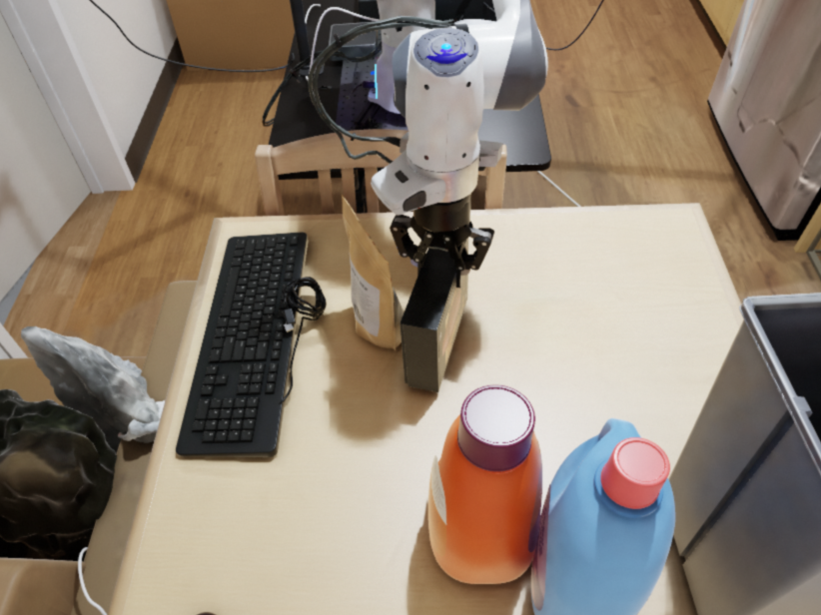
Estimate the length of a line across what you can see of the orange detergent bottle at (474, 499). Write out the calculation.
Physical span: about 12.3 cm
Edge pixels: (428, 495), (541, 506)
Apparent span = sqrt((541 - 428)^2 + (506 - 495)^2) = 114 px
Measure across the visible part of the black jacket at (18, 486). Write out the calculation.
Physical span: about 21.8 cm
Edge pixels: (0, 536), (51, 400)
Apparent span = sqrt((51 - 0)^2 + (536 - 400)^2) = 145 px
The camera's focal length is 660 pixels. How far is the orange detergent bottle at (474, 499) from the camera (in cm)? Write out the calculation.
Distance from the camera = focal length * physical span / apparent span = 660 * 12.3 / 114 = 71.2 cm
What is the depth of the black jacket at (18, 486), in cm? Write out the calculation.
Distance from the camera = focal length * physical span / apparent span = 660 * 21.8 / 145 = 99.2 cm
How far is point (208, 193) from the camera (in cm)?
255.7
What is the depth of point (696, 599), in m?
0.767
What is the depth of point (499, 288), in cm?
110.7
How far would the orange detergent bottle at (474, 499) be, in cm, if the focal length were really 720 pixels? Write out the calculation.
Distance from the camera = focal length * physical span / apparent span = 720 * 12.3 / 114 = 77.7 cm
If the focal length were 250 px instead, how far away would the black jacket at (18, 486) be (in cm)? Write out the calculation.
Distance from the camera = focal length * physical span / apparent span = 250 * 21.8 / 145 = 37.6 cm
